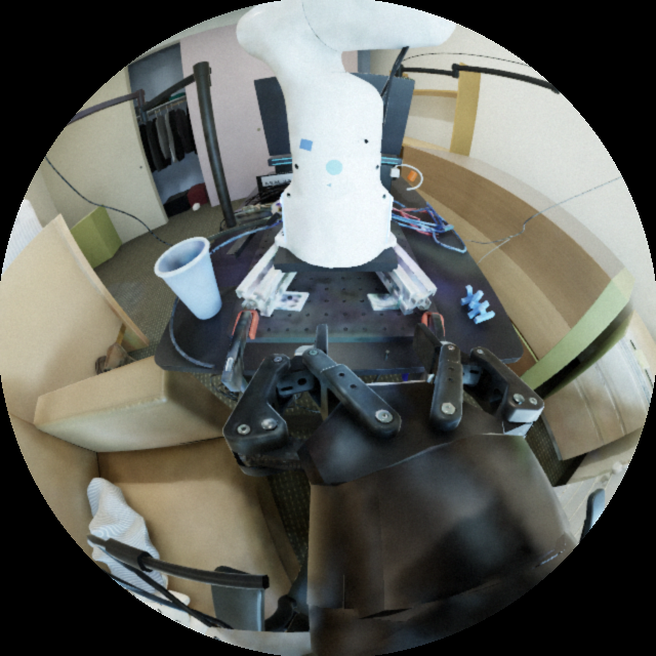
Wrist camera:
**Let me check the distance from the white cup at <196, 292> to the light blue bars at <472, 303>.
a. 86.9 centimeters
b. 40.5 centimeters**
b. 40.5 centimeters

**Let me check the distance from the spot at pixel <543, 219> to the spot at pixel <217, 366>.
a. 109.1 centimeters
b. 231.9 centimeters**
a. 109.1 centimeters

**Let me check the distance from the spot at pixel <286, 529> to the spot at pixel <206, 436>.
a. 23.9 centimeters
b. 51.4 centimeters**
b. 51.4 centimeters

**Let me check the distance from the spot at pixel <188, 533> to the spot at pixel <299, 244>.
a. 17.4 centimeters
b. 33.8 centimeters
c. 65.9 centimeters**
c. 65.9 centimeters

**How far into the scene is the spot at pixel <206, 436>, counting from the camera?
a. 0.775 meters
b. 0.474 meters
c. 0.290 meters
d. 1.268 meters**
b. 0.474 meters

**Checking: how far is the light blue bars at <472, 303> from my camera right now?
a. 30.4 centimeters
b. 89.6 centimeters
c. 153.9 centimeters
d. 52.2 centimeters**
a. 30.4 centimeters

